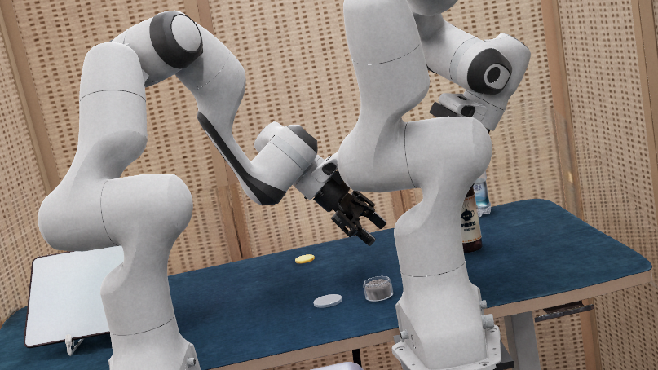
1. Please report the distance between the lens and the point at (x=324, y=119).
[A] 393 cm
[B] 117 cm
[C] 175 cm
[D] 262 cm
D
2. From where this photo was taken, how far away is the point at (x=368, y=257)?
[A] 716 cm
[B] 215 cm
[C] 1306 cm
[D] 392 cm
B
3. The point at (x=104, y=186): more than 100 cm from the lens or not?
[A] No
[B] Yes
B
